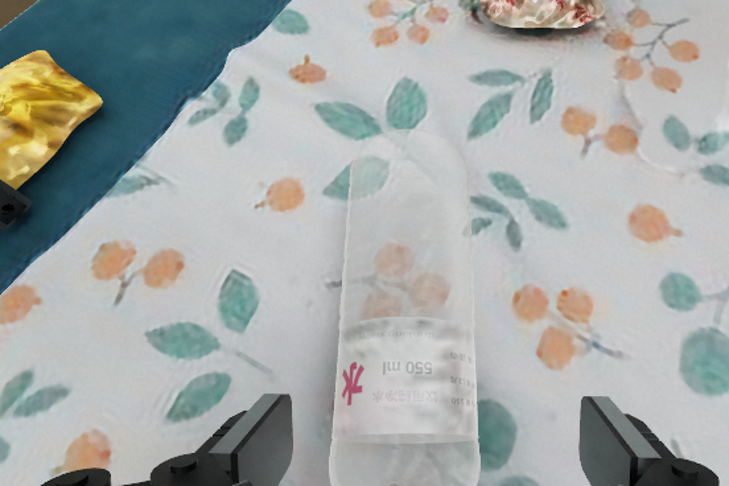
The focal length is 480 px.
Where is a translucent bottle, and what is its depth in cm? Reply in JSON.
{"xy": [423, 482], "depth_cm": 16.9}
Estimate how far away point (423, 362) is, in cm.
18.5
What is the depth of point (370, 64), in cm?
33.0
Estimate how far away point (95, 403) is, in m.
0.238
